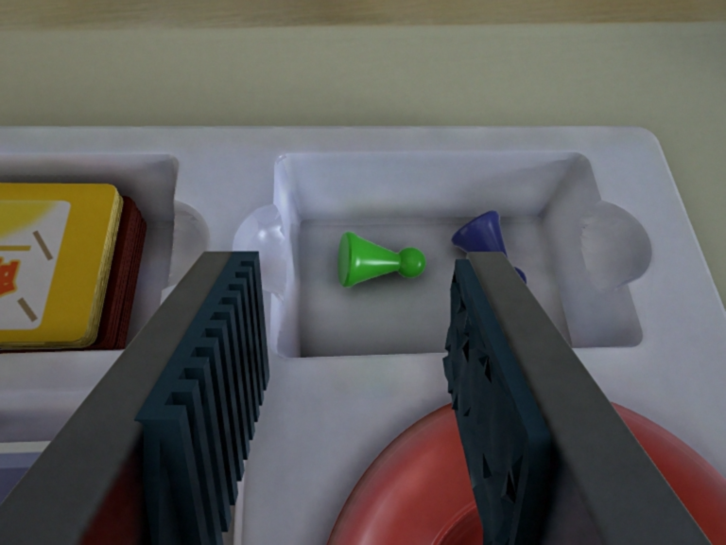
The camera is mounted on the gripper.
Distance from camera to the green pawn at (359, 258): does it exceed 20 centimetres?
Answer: nope
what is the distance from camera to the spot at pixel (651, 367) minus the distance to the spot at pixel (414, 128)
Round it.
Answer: -3 centimetres
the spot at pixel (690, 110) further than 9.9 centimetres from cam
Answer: yep
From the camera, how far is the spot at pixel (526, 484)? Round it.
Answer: 5 centimetres
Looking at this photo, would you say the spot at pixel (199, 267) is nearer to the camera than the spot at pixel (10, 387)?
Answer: yep
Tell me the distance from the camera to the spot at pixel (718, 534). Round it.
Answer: 12 centimetres
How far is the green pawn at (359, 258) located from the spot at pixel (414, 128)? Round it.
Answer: 4 centimetres
